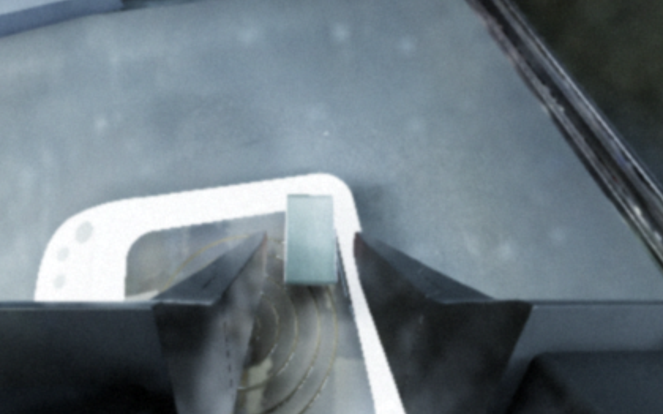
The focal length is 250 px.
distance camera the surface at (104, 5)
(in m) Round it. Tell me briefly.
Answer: The surface at (104, 5) sits about 0.20 m away.
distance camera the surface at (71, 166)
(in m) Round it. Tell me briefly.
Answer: The surface at (71, 166) sits about 0.16 m away.
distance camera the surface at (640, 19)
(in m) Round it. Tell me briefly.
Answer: The surface at (640, 19) sits about 0.20 m away.
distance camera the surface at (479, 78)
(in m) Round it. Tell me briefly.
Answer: The surface at (479, 78) sits about 0.25 m away.
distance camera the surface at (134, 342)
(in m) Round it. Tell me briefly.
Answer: The surface at (134, 342) sits about 0.03 m away.
